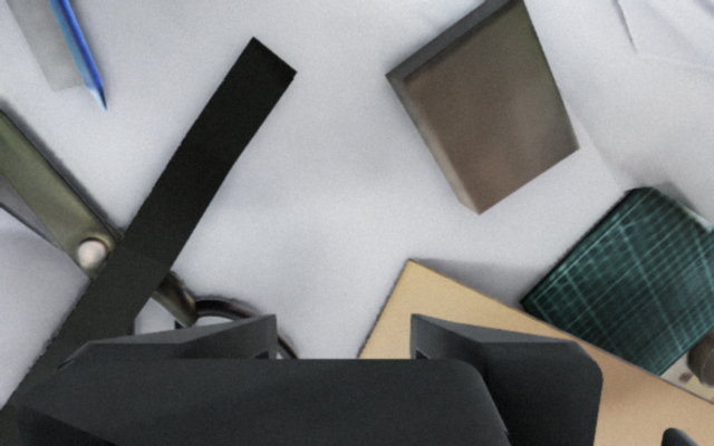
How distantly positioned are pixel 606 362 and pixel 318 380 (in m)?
0.241

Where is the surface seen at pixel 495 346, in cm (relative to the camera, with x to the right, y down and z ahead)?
(2.4, 2.1, 7.7)

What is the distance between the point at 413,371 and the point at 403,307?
20.2 cm

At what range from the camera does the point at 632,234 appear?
325 mm

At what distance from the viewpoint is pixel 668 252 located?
0.348 meters

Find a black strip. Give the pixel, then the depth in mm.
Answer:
(187, 166), 199 mm

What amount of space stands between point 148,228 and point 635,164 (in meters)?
0.295

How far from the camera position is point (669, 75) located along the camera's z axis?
0.255 meters

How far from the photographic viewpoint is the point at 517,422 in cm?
7.8

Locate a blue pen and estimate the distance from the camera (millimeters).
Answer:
[68,30], 165 millimeters

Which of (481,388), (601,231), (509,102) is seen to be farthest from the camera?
(601,231)

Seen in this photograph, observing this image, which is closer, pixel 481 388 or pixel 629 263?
pixel 481 388

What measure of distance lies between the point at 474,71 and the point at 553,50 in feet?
0.217

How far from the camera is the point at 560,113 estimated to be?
0.778ft

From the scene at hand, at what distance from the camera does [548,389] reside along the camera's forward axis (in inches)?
3.00

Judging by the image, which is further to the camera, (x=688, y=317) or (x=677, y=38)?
(x=688, y=317)

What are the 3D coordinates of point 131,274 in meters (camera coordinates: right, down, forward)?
(-0.100, 0.023, 0.199)

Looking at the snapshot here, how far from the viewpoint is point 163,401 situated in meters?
0.066

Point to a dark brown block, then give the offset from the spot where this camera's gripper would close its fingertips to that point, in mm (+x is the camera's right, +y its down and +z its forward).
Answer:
[500, 73], offset (73, -110, 62)

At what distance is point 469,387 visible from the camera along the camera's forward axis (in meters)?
0.065
